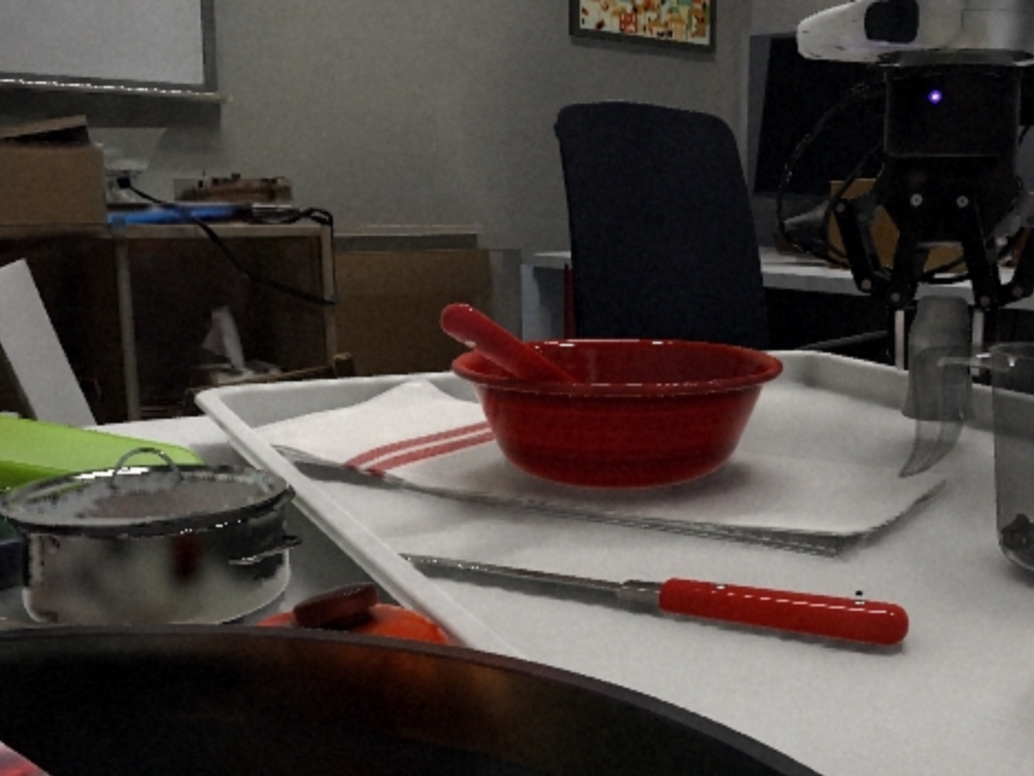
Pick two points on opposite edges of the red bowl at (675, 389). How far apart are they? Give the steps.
Real span ≈ 12.7 cm
Opposite edges: (485, 414), (751, 414)
Span in pixels = 751 - 485 = 266 px
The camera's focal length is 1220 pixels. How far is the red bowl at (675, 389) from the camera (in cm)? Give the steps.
Distance from the camera = focal length · real span / span in pixels = 1220 · 12.7 / 266 = 58.2 cm
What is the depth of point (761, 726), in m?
0.337
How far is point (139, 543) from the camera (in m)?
0.402
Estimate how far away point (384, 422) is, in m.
0.684
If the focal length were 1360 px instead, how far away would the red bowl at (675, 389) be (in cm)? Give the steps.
Distance from the camera = focal length · real span / span in pixels = 1360 · 12.7 / 266 = 64.9 cm
